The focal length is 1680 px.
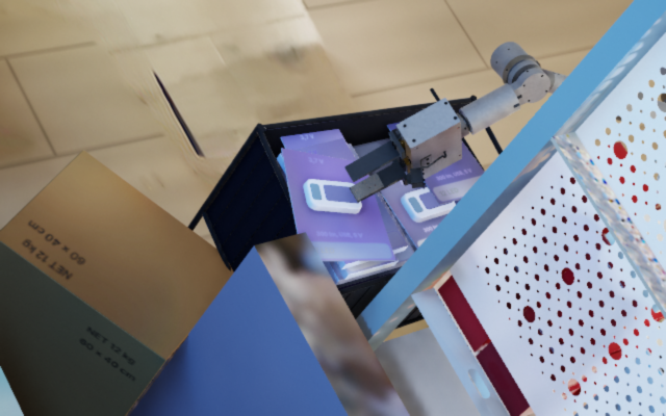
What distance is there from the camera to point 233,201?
103.51 inches

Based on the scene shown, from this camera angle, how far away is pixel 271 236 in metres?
2.57

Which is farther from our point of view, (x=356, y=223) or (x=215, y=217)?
(x=215, y=217)

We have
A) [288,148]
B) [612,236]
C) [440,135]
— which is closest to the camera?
[612,236]

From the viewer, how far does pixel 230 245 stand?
8.731 ft

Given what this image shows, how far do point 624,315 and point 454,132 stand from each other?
393 mm

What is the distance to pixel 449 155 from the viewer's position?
2491mm

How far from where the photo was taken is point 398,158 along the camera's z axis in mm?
2511

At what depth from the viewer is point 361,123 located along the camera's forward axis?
2.67 metres

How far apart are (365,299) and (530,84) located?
414mm

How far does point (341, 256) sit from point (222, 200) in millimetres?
282

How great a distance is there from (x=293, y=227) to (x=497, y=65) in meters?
0.39

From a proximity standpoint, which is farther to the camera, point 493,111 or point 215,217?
point 215,217

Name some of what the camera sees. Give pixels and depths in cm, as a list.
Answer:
- flat purple box (327, 148): 257.1 cm

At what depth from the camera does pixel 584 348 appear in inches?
89.34

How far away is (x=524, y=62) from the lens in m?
2.48

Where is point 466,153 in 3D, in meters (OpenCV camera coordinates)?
(0.219, -0.090, 2.748)

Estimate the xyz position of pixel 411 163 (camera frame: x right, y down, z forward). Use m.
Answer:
(0.115, -0.065, 2.462)
